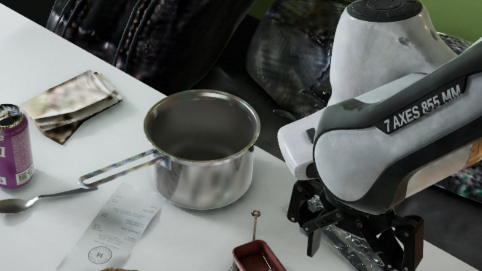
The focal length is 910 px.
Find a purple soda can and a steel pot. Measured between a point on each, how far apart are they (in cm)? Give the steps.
Purple soda can: at (14, 172), depth: about 135.6 cm
Steel pot: at (209, 162), depth: about 127.2 cm
Difference in the image plane: about 29.1 cm
Depth difference = 135.6 - 127.2 = 8.4 cm
Straight-line distance = sqrt(difference in the image plane^2 + depth difference^2) = sqrt(29.1^2 + 8.4^2) = 30.3 cm
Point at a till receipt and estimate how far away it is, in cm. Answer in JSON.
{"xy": [130, 224], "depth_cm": 131.5}
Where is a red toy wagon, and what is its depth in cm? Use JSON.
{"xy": [245, 253], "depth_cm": 122.2}
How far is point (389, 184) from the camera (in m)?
0.72
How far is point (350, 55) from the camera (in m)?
0.83
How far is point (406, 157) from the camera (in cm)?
69.6
